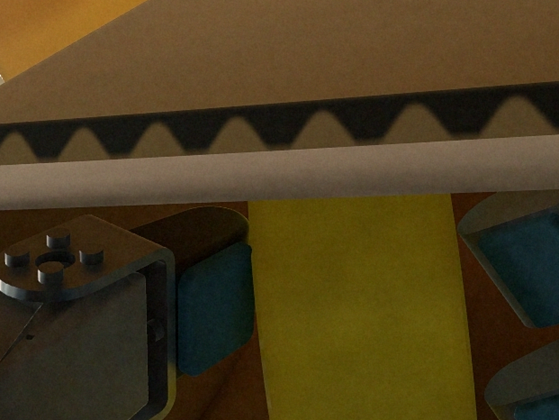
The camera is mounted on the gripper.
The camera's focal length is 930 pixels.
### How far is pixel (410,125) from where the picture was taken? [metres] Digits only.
0.055

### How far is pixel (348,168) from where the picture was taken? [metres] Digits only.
0.075

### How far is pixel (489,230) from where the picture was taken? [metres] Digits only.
0.174

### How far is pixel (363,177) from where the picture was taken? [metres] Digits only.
0.087

